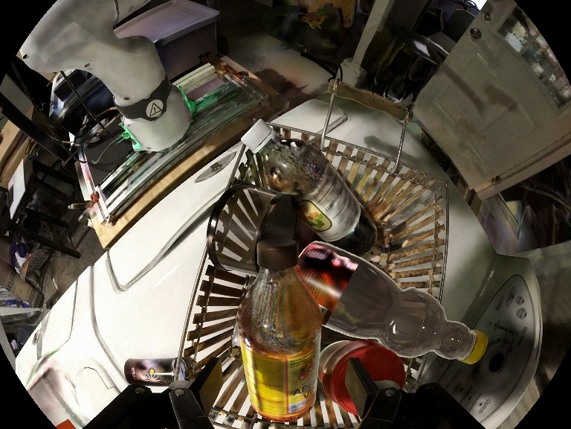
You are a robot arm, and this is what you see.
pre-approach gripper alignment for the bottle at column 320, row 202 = right by 3 centimetres and up by 12 centimetres
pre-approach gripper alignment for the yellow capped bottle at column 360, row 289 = right by 7 centimetres and up by 4 centimetres
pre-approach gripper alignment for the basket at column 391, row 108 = right by 12 centimetres and up by 23 centimetres
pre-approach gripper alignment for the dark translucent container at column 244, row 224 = left by 3 centimetres and up by 10 centimetres
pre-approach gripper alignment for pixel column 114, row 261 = left by 31 centimetres and up by 3 centimetres
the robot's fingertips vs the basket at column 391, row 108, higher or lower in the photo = lower
